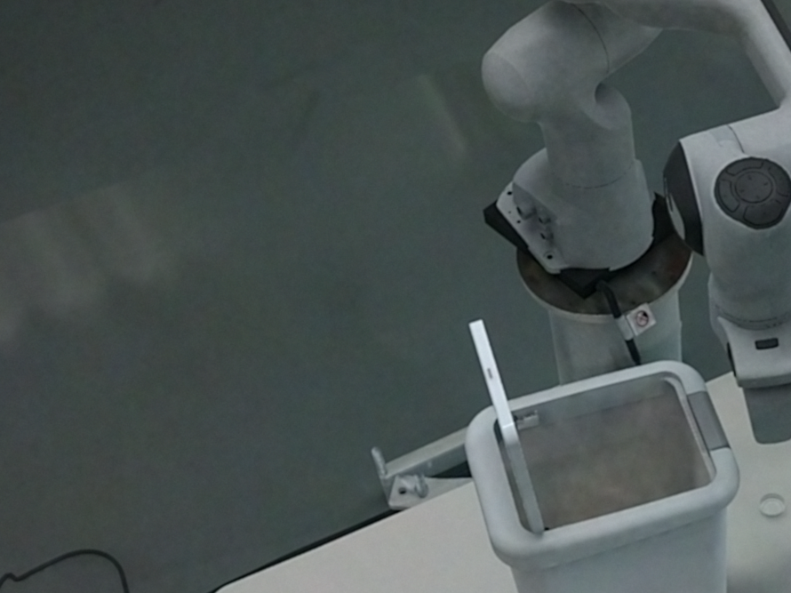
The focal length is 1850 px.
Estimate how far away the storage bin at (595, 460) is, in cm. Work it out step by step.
Actual size ≈ 25.5 cm
Opposite edges: (485, 523), (734, 454)
Size in pixels = √((734 − 485)² + (523 − 454)²) = 258 px
Depth = focal length × actual size ÷ size in pixels = 1850 × 25.5 ÷ 258 = 182.8 cm
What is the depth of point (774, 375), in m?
1.67
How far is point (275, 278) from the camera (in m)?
3.54
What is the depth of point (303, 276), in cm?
353.2
